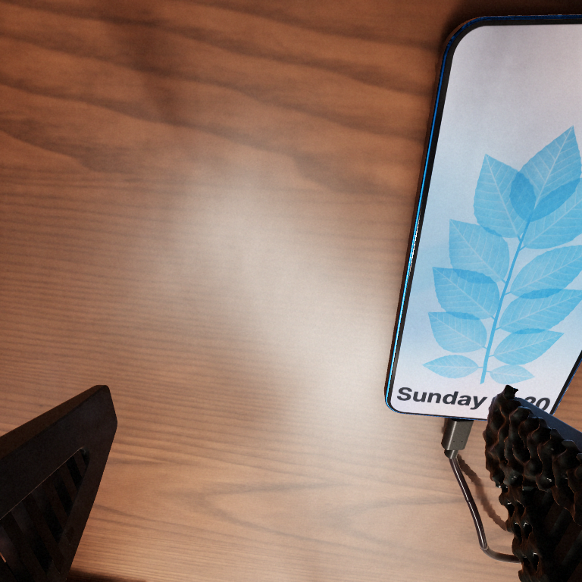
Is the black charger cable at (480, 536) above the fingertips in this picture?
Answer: no
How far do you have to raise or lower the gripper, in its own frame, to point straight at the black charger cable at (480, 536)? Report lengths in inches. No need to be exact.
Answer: down by 6 inches
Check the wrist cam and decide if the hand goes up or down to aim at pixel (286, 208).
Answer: up
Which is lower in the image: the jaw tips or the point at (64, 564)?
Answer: the point at (64, 564)
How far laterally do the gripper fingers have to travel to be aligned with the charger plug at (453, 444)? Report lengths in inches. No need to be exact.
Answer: right by 3 inches
